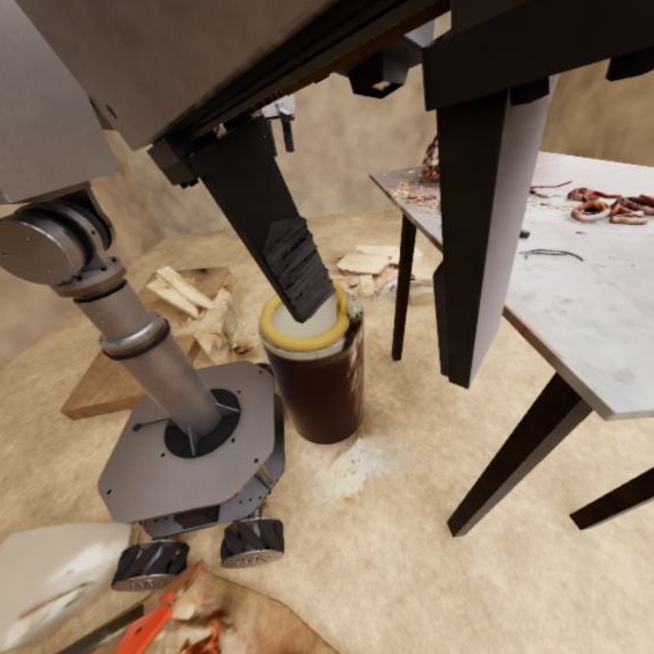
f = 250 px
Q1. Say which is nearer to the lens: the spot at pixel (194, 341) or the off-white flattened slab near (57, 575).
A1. The nearer one is the off-white flattened slab near (57, 575).

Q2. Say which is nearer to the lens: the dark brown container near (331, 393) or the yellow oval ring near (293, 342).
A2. The nearer one is the yellow oval ring.

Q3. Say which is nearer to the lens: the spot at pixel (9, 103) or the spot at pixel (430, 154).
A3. The nearer one is the spot at pixel (9, 103).

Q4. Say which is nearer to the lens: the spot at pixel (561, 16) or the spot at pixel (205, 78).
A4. The nearer one is the spot at pixel (561, 16).

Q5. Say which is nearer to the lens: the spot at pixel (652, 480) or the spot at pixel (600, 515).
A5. The nearer one is the spot at pixel (652, 480).

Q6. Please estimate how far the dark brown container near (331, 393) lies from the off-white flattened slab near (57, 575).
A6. Straight line: 97.0 centimetres.

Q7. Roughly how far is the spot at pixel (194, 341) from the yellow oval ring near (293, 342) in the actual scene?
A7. Just about 115.3 centimetres.

